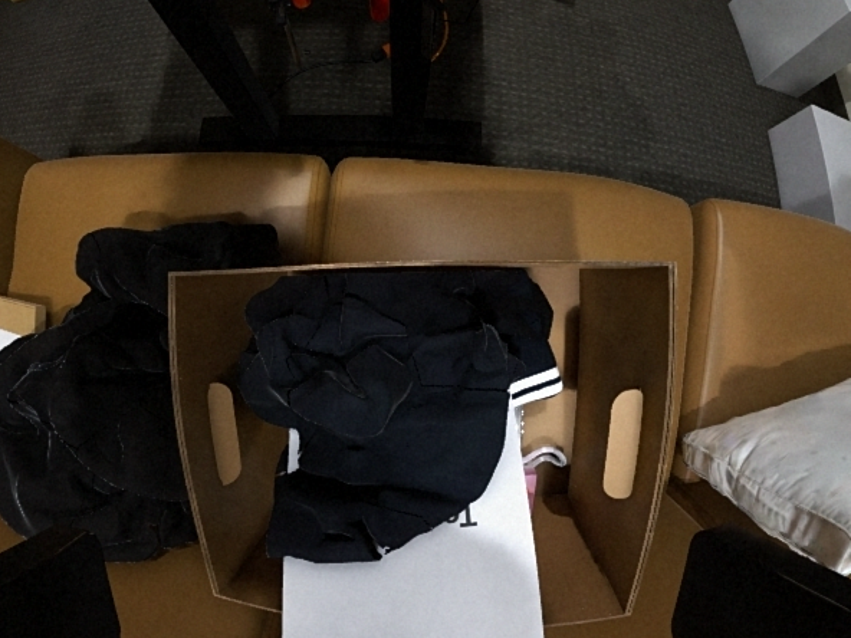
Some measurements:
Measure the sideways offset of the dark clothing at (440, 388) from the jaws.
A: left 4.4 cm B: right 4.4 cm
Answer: B
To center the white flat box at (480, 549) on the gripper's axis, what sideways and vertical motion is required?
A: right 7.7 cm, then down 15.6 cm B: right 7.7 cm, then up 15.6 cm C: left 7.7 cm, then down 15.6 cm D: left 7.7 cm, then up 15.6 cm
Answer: A
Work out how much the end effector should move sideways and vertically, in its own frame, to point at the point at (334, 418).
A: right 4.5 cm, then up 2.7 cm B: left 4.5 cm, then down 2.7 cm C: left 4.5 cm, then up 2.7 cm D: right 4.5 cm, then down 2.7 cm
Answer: B
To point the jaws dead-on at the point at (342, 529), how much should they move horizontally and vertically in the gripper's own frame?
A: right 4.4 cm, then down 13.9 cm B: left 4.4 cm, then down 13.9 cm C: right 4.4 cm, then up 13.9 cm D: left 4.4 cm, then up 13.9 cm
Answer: B
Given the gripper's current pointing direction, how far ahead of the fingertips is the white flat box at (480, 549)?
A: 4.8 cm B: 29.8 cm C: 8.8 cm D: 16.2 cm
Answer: B
